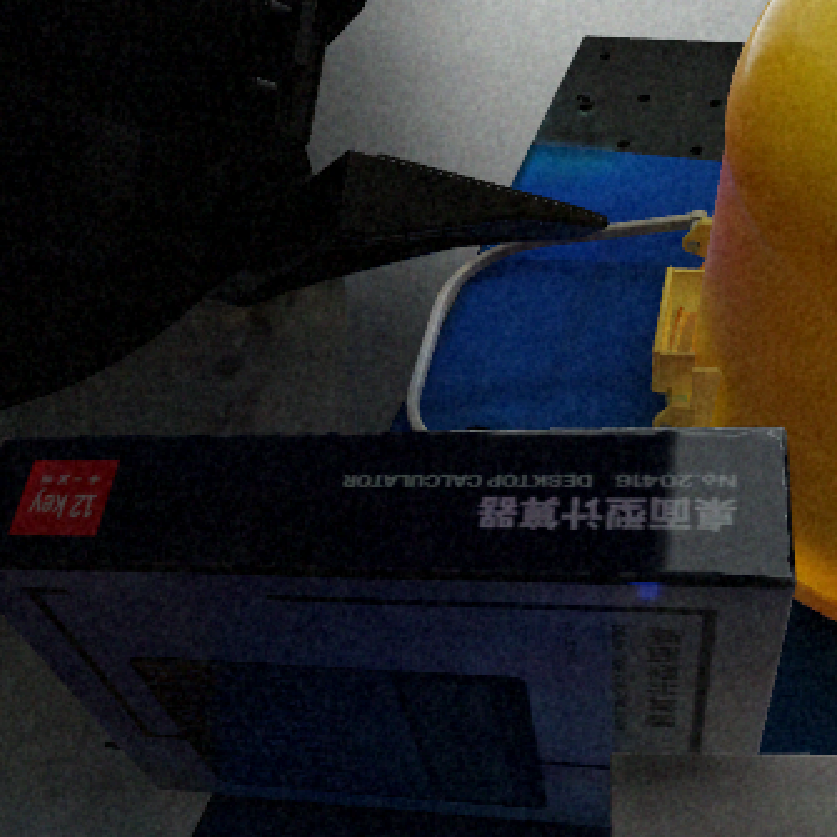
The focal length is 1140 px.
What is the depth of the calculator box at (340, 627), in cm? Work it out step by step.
Actual size ≈ 17.2 cm
Edge pixels: (15, 627), (786, 627)
Apparent size = 786 - 15 = 771 px
Depth = focal length * actual size / apparent size = 1140 * 17.2 / 771 = 25.4 cm
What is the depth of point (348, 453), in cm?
24.5
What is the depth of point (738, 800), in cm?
22.1
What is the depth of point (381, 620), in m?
0.24
